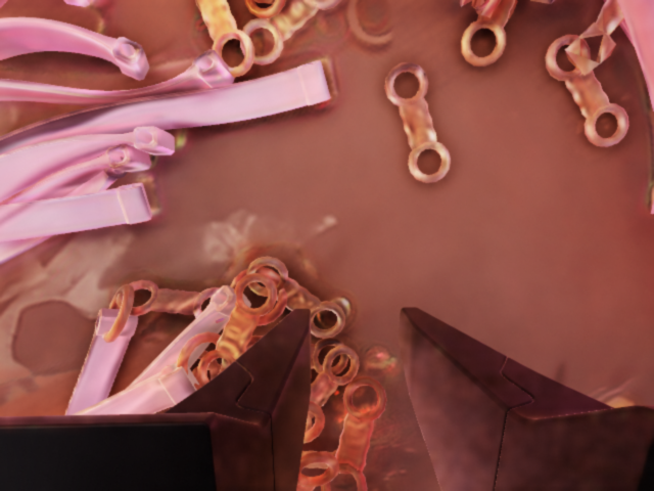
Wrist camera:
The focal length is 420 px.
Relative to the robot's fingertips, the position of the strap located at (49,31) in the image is higher.
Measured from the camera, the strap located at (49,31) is 18.4 cm away.
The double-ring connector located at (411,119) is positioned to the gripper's right.
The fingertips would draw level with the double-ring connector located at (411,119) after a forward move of 11.6 cm.
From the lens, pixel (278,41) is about 20.1 cm away.
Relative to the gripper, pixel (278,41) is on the left.
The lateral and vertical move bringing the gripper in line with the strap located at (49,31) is 12.5 cm left and 8.5 cm up.
